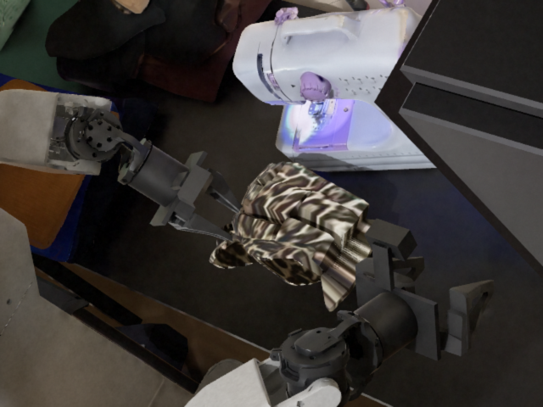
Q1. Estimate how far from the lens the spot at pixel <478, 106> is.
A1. about 2.3 ft

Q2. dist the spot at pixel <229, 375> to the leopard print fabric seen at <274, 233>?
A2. about 1.3 ft

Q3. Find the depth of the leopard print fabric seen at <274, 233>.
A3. about 6.4 ft

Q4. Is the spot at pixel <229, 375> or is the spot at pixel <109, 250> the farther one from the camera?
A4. the spot at pixel <109, 250>

